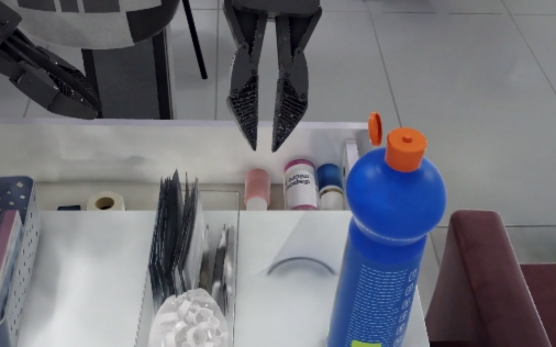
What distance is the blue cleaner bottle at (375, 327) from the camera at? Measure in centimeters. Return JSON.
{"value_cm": 64.4}
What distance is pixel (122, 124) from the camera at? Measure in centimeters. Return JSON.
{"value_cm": 101.9}
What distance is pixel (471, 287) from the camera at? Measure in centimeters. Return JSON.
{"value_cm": 116.4}
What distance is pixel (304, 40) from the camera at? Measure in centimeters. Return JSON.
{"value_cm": 69.5}
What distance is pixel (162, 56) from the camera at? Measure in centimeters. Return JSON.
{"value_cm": 131.0}
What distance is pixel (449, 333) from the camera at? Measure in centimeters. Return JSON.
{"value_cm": 129.3}
